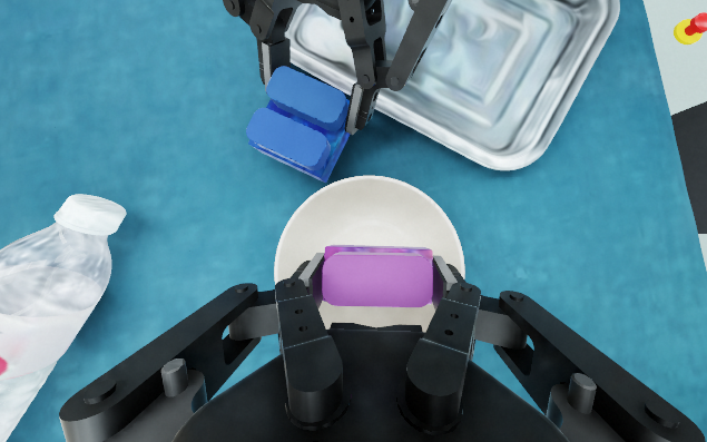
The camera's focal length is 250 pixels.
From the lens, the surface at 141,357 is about 7.5 cm away.
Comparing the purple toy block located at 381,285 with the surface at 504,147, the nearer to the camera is the purple toy block located at 381,285.
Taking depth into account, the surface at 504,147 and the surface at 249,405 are 22.8 cm apart.
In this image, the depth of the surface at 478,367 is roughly 6.6 cm.
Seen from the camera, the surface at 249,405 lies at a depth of 6.0 cm.
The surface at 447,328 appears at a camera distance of 7.2 cm.
